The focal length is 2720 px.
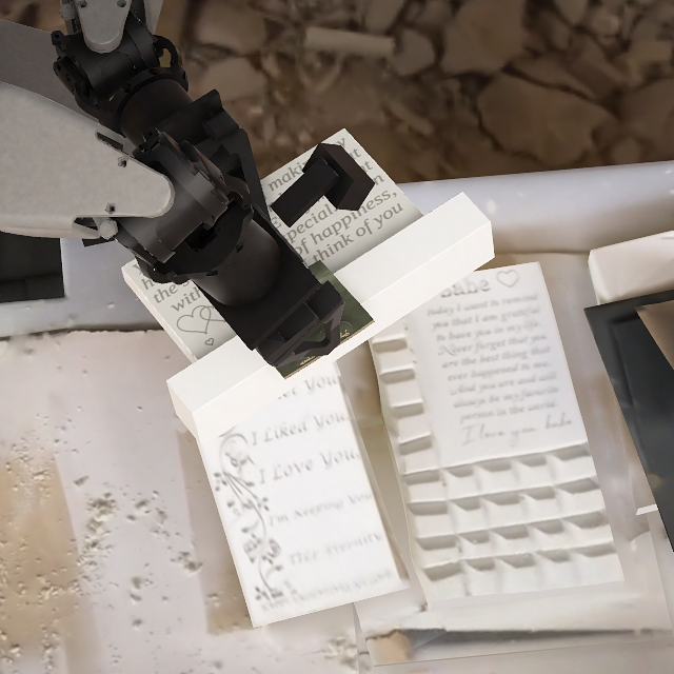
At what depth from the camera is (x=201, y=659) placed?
6.539 ft

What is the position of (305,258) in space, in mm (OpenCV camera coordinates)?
(-23, -57, 1975)

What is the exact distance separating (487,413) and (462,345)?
60 mm

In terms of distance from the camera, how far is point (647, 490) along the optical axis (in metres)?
2.06

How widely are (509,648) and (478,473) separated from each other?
0.14 metres

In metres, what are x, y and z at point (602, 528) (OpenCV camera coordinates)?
(0.199, 0.143, 2.040)

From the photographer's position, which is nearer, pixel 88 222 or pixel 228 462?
pixel 88 222

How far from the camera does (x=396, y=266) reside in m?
1.95

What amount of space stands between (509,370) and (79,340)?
0.34 m

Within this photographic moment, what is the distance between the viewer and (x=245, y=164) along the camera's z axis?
79.07 inches

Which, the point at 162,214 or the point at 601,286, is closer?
the point at 162,214

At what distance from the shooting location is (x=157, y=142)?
173.5cm

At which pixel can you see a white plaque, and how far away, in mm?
(530,506), 2045 mm

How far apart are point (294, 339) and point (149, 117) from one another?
0.29 m

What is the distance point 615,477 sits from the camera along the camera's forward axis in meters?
2.08

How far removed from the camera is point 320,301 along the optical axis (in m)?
1.84

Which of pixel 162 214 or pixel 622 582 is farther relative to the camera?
pixel 622 582

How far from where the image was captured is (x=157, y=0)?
214.8 centimetres
